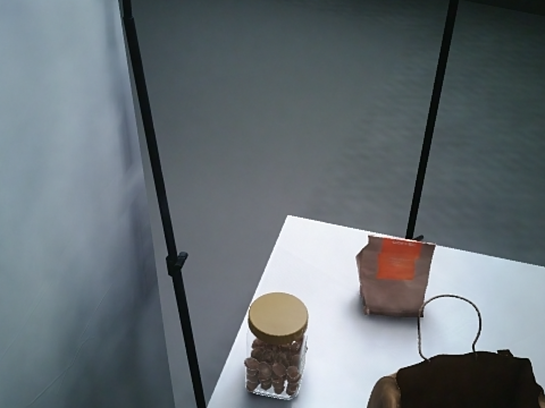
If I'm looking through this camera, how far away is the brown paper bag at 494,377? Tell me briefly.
Around 1.03 m.
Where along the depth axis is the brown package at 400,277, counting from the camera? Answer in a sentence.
It's 1.34 m away.
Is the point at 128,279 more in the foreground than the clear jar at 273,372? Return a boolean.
False
